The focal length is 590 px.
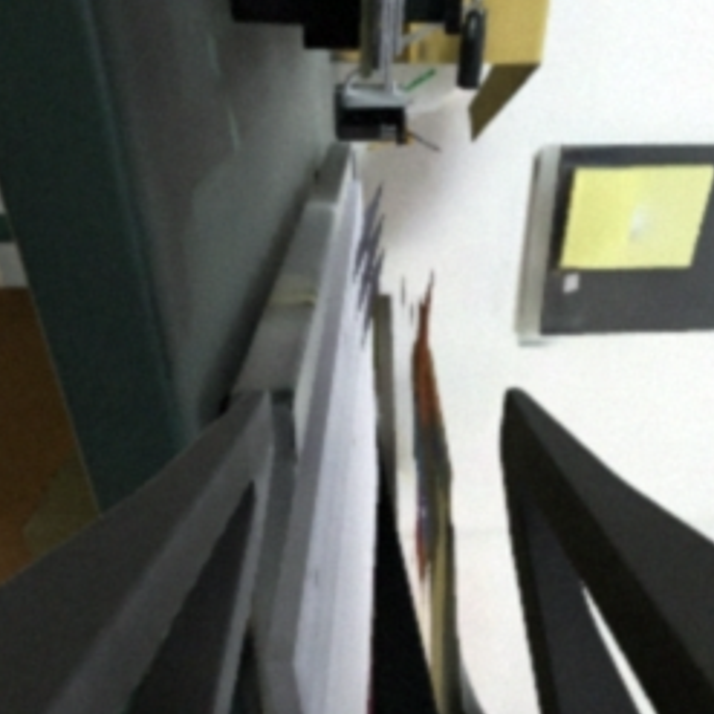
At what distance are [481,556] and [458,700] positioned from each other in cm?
74.9

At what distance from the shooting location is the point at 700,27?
2.649 feet

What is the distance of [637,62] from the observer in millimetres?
848

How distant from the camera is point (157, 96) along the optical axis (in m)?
0.171

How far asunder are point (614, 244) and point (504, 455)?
1012mm

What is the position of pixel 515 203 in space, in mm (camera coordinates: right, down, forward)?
(295, -289, 1021)

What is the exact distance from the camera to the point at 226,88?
0.243m

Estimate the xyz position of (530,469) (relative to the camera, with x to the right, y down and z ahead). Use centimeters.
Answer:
(2.6, 1.5, 9.1)

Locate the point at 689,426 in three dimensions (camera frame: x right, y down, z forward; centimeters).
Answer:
(77.0, 13.9, 135.3)

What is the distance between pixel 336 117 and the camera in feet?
2.451

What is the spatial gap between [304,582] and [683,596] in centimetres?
16.1

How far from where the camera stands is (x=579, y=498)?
7.2cm

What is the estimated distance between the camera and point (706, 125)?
0.910 meters

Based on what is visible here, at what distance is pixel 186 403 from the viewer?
215 millimetres

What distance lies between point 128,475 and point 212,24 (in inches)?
6.61

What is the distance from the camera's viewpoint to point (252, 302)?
30.9cm
